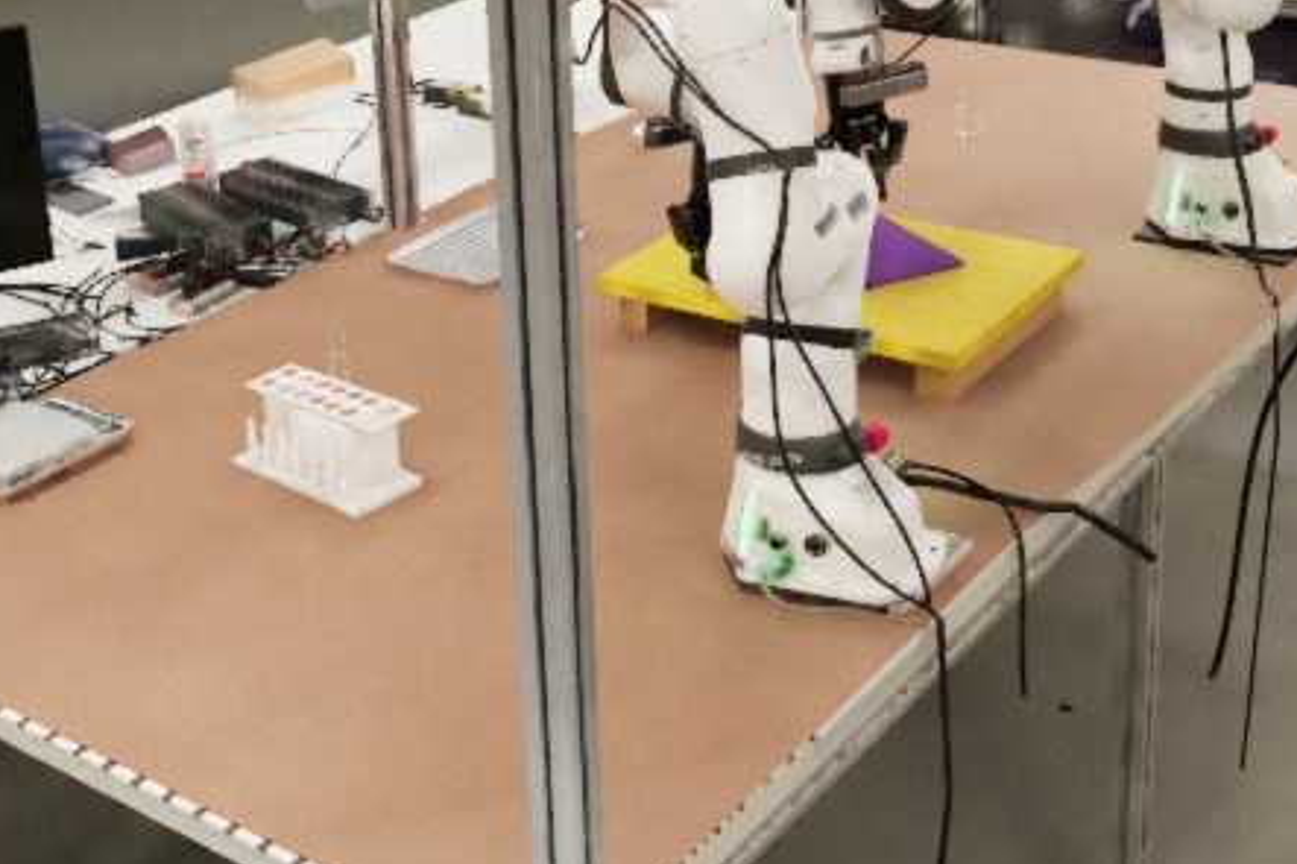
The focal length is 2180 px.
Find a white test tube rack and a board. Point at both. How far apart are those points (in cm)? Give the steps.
White test tube rack: pixel (364, 481), depth: about 238.8 cm
Board: pixel (926, 317), depth: about 256.1 cm
Offset in the image plane: about 67.1 cm
Depth offset = 256.1 - 238.8 = 17.3 cm
Distance = sqrt(offset in the image plane^2 + depth offset^2) = sqrt(67.1^2 + 17.3^2) = 69.3 cm
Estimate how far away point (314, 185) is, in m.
3.249
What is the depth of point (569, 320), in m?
1.470
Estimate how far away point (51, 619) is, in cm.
218.2
